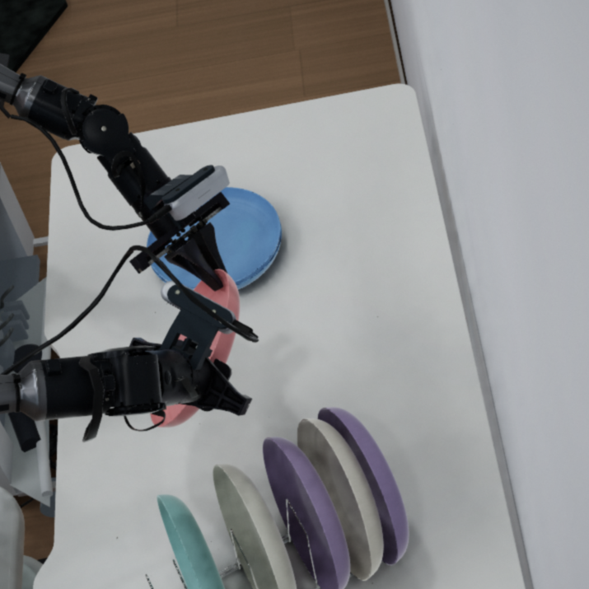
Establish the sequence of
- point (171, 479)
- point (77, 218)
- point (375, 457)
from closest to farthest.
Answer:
point (375, 457)
point (171, 479)
point (77, 218)

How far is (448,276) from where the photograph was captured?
1975 mm

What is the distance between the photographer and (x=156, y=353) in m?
1.38

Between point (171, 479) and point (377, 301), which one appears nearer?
point (171, 479)

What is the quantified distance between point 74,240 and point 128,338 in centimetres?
23.3

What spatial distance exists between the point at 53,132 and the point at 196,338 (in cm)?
37.2

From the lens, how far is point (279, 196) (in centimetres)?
213.7

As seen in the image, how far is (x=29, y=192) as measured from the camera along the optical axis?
3372 mm

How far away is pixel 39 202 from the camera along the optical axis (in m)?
3.34

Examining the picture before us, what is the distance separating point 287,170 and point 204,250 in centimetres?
51.7

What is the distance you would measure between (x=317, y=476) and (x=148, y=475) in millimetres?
349

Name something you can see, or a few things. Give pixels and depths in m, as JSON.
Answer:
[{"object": "green plate", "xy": [189, 544], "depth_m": 1.526}]

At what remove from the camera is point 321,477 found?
5.680ft

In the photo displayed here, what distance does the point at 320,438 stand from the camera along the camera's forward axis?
169.4 centimetres

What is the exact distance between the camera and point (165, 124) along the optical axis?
3447 millimetres

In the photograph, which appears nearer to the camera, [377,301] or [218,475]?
[218,475]

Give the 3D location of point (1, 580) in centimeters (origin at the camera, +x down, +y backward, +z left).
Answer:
(43.4, -213.6, 44.5)

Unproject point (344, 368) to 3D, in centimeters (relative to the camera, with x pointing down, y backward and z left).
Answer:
(10.0, -190.0, -6.8)
